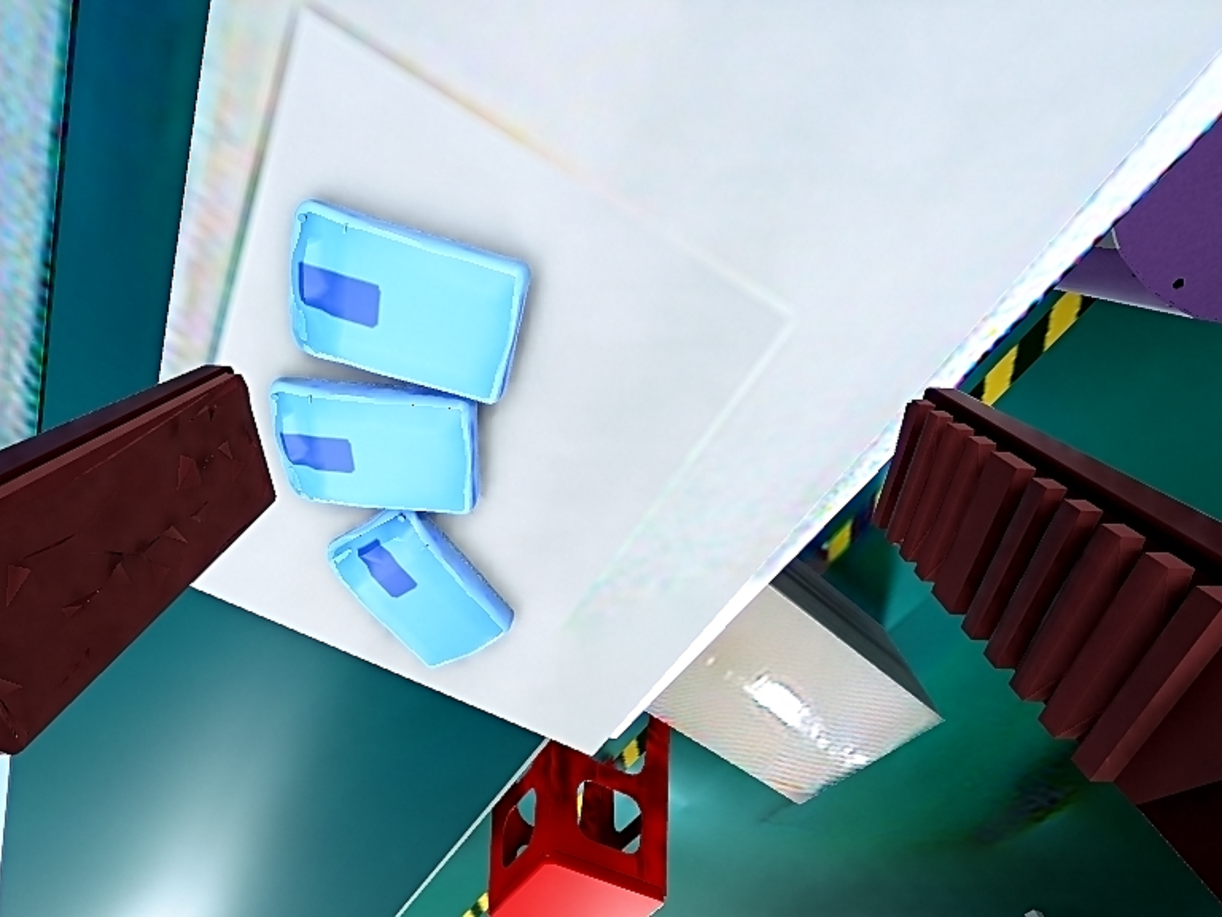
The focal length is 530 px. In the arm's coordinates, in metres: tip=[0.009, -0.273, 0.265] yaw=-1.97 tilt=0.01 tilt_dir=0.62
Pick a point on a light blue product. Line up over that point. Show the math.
Light blue product: pixel (390, 322)
Going straight down, the gripper lands at: (589, 281)
Error right in the picture ≈ -0.083 m
Error up in the picture ≈ -0.017 m
Picture right, in the arm's axes = (cos(yaw), sin(yaw)) = (cos(-1.97), sin(-1.97)) = (-0.389, -0.921)
Picture up, in the arm's axes = (-sin(yaw), cos(yaw)) = (0.921, -0.389)
Move = error right * picture right + error up * picture up = -0.083 * (-0.389, -0.921) + (-0.017) * (0.921, -0.389) = (0.017, 0.083) m
Goal = tip + move = (0.009, -0.273) + (0.017, 0.083) = (0.026, -0.190) m
Distance to move = sqrt(0.017^2 + 0.083^2) = 0.085 m
Lined up already (within 0.02 m)? 0.085 >= 0.02, so no
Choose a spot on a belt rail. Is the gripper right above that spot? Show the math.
Belt rail: pixel (18, 145)
Going straight down, the gripper lands at: (589, 281)
Error right in the picture ≈ -0.249 m
Error up in the picture ≈ 0.048 m
Picture right, in the arm's axes = (cos(yaw), sin(yaw)) = (cos(-1.97), sin(-1.97)) = (-0.389, -0.921)
Picture up, in the arm's axes = (-sin(yaw), cos(yaw)) = (0.921, -0.389)
Move = error right * picture right + error up * picture up = -0.249 * (-0.389, -0.921) + 0.048 * (0.921, -0.389) = (0.141, 0.211) m
Goal = tip + move = (0.009, -0.273) + (0.141, 0.211) = (0.150, -0.062) m
Distance to move = sqrt(0.141^2 + 0.211^2) = 0.254 m
Lined up (within 0.02 m)? 0.254 >= 0.02, so no
